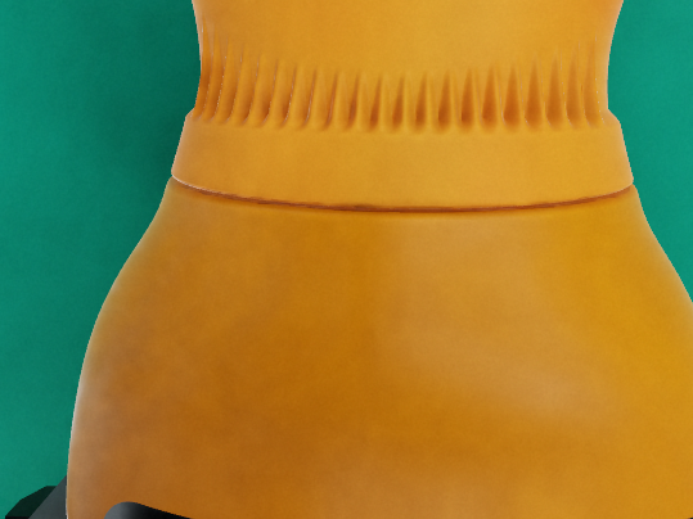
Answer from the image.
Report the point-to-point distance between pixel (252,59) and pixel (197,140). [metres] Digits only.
0.011

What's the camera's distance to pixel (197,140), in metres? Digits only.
0.103

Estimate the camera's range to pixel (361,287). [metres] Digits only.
0.089

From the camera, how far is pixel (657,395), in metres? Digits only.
0.094

